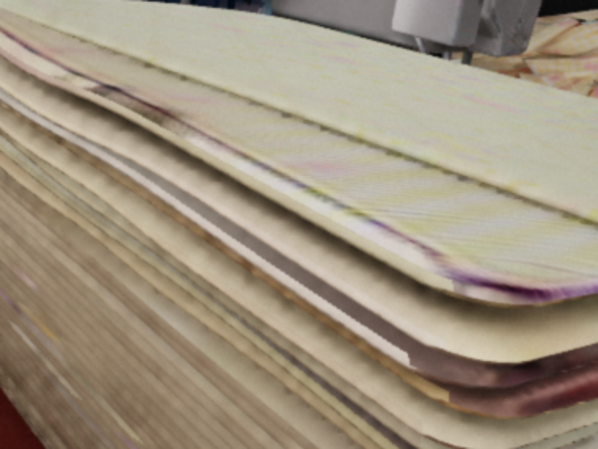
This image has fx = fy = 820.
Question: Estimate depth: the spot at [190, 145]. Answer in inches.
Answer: approximately 6.6 in

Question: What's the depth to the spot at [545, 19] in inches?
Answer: approximately 48.0 in

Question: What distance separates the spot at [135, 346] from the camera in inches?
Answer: approximately 7.9 in

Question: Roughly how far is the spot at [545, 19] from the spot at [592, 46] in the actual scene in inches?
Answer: approximately 6.0 in

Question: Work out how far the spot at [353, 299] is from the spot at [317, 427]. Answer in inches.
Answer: approximately 1.3 in

